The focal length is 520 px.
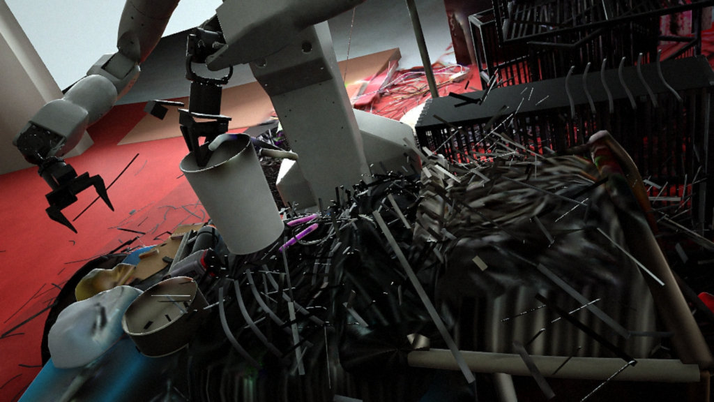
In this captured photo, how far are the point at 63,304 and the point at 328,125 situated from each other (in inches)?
31.69

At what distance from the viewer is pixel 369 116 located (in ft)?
5.831

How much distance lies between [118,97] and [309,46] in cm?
60.5

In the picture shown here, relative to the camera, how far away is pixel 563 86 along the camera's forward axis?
1.366 meters

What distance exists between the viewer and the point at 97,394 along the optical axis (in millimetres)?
931

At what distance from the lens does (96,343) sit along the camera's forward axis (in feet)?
3.349

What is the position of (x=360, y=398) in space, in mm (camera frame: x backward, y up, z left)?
(-693, -263, -5)

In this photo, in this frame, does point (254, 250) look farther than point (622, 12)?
No

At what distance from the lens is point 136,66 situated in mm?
1550

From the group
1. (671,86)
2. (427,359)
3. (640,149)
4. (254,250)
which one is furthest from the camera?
(640,149)

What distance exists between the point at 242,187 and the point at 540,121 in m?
0.791

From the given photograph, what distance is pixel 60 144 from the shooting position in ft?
4.049

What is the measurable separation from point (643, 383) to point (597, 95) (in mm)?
673

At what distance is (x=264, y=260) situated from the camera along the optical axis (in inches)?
42.49

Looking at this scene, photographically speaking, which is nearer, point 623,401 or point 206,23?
point 206,23

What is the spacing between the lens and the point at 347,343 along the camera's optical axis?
642 mm

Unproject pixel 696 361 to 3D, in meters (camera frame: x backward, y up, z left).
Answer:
(-0.555, -0.170, -0.362)
